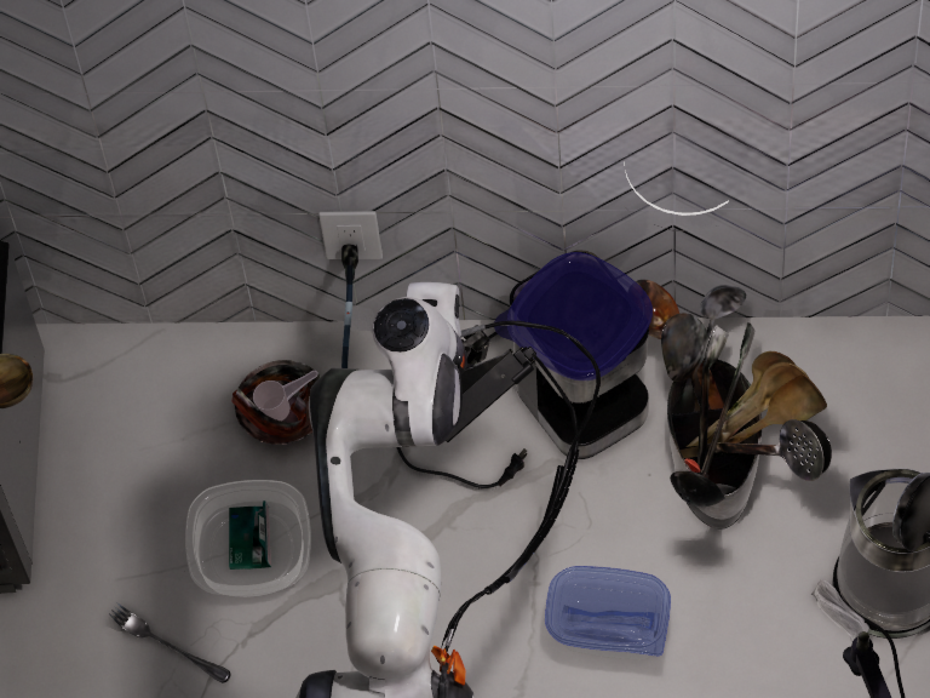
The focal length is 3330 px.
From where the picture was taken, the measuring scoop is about 467 cm away.
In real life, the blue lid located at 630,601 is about 16 cm long.
